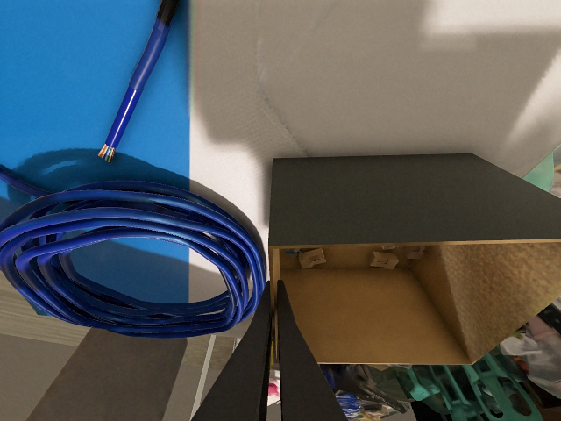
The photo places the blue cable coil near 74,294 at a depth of 18.8 centimetres.
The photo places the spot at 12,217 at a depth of 12.5 centimetres.
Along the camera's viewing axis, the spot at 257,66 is 10.3 centimetres out.
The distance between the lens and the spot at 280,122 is 11.9 centimetres.
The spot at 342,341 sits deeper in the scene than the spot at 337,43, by 4.8 centimetres.
